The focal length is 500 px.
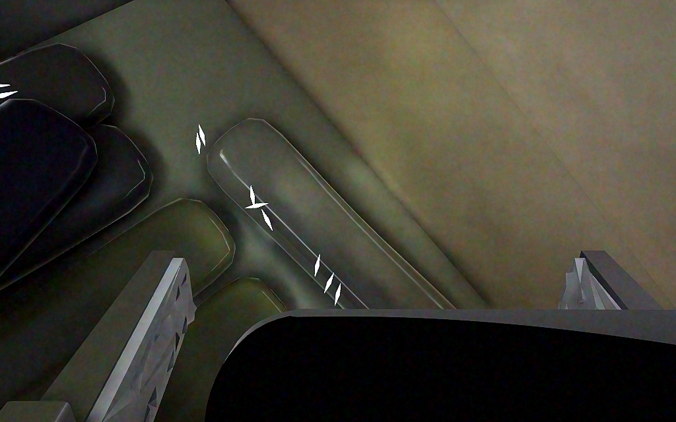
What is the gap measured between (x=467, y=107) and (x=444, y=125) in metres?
0.022

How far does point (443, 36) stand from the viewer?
253mm

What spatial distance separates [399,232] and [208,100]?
15.9 cm

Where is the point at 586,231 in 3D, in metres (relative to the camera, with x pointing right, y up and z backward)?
(0.133, -0.011, -0.266)

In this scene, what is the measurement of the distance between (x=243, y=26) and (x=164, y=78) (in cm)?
7.3

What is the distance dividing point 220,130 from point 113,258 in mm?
111

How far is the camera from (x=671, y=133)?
18.8 cm

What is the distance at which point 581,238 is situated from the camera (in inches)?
10.69

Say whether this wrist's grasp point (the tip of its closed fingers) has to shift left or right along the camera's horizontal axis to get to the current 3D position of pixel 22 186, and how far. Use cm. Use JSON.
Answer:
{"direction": "left", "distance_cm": 14.8}

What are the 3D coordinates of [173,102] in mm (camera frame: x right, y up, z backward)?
(-105, 70, -318)

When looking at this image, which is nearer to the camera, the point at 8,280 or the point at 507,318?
the point at 507,318

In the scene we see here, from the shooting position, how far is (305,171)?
30.8cm

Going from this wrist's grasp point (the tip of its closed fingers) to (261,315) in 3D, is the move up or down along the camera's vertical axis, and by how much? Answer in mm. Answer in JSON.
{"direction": "down", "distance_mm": 42}

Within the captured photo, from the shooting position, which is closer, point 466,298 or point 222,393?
point 222,393

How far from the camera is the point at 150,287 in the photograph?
3.30 inches

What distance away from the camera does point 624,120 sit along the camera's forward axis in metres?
0.202

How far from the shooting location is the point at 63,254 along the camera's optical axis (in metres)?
0.270

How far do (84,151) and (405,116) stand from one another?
0.592 ft

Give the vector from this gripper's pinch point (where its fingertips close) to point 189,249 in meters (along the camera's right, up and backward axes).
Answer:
(-0.088, -0.006, -0.170)

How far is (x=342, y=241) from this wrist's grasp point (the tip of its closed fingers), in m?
0.205

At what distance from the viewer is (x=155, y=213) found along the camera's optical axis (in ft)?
0.890

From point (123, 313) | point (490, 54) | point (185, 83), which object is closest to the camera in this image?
point (123, 313)

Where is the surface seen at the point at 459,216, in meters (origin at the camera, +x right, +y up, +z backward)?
(0.081, -0.004, -0.330)

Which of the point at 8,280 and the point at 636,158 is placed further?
the point at 8,280

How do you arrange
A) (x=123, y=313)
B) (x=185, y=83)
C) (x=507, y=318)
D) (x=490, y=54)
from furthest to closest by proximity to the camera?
(x=185, y=83) → (x=490, y=54) → (x=123, y=313) → (x=507, y=318)

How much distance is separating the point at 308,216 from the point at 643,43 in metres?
0.187

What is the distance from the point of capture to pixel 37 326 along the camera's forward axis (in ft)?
0.760
